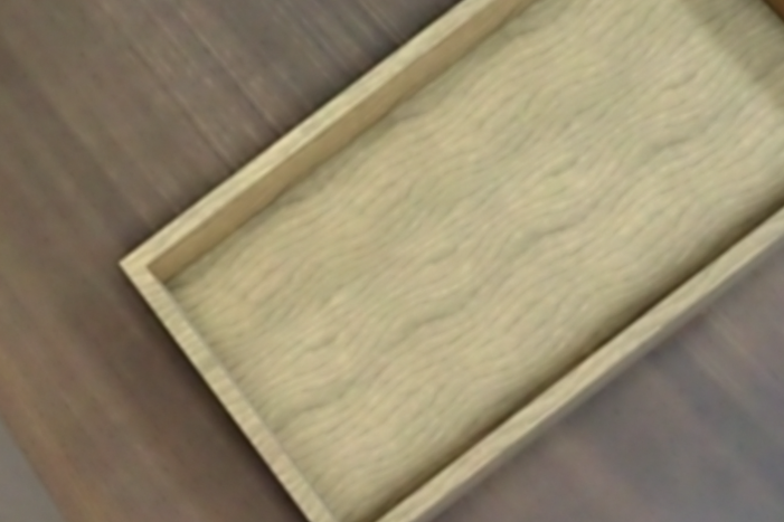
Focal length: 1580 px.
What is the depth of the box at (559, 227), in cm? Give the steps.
True size ≈ 16.3 cm
Edges: (413, 38), (652, 348)
Size in the image = √((652 − 413)² + (348 − 38)²) = 391 px
Depth = focal length × true size / size in the image = 1580 × 16.3 / 391 = 65.9 cm
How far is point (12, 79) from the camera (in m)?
0.74
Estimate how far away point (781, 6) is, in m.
0.67
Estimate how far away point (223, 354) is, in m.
0.69
